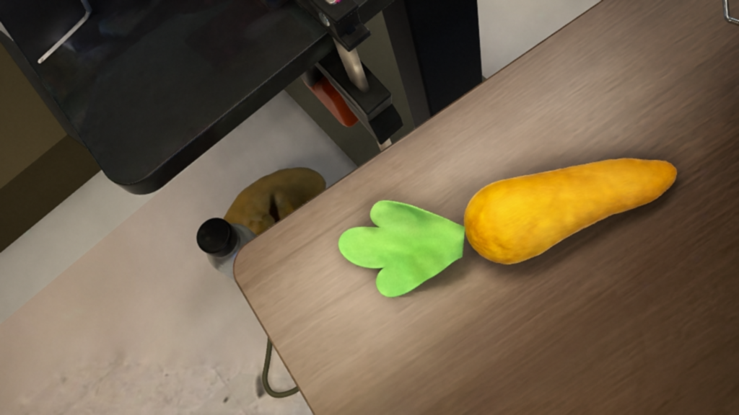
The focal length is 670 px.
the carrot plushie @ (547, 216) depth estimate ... 13 inches.
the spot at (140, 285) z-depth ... 46 inches.
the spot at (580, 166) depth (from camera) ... 13 inches.
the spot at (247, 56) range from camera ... 16 inches.
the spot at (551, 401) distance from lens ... 13 inches.
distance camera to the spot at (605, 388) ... 13 inches.
